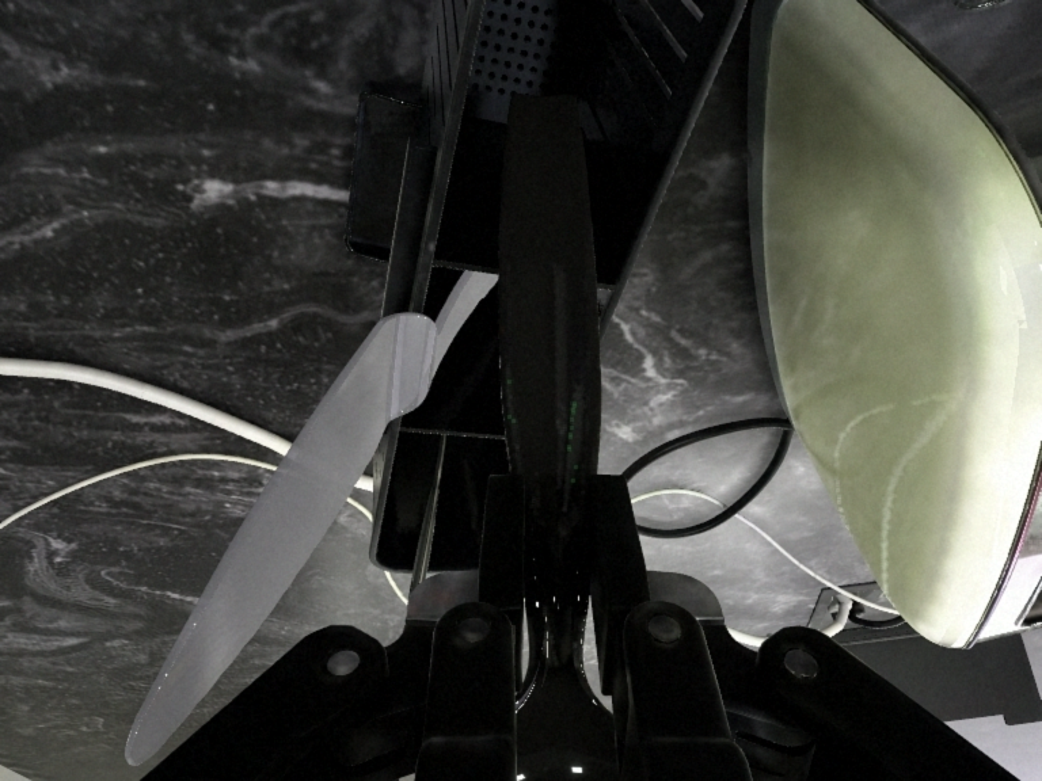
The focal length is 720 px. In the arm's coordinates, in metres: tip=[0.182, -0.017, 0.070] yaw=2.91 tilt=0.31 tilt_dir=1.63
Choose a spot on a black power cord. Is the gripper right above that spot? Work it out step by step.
Black power cord: pixel (723, 430)
Where the gripper would land: (519, 273)
Gap right in the picture ≈ 0.125 m
Gap up in the picture ≈ -0.187 m
Picture right, in the arm's axes = (cos(yaw), sin(yaw)) = (cos(2.91), sin(2.91)) = (-0.973, 0.230)
Picture up, in the arm's axes = (-sin(yaw), cos(yaw)) = (-0.230, -0.973)
Move = gap right * picture right + gap up * picture up = 0.125 * (-0.973, 0.230) + (-0.187) * (-0.230, -0.973) = (-0.079, 0.211) m
New position = tip + move = (0.182, -0.017) + (-0.079, 0.211) = (0.103, 0.194) m
Length of the move = sqrt((-0.079)^2 + 0.211^2) = 0.225 m
Lined up (within 0.02 m)? 0.225 >= 0.02, so no
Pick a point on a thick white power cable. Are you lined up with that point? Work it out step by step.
Thick white power cable: pixel (196, 411)
Where the gripper would land: (519, 273)
Gap right in the picture ≈ -0.163 m
Gap up in the picture ≈ -0.155 m
Picture right, in the arm's axes = (cos(yaw), sin(yaw)) = (cos(2.91), sin(2.91)) = (-0.973, 0.230)
Picture up, in the arm's axes = (-sin(yaw), cos(yaw)) = (-0.230, -0.973)
Move = gap right * picture right + gap up * picture up = -0.163 * (-0.973, 0.230) + (-0.155) * (-0.230, -0.973) = (0.194, 0.113) m
New position = tip + move = (0.182, -0.017) + (0.194, 0.113) = (0.376, 0.096) m
Length of the move = sqrt(0.194^2 + 0.113^2) = 0.225 m
Lined up (within 0.02 m)? 0.225 >= 0.02, so no
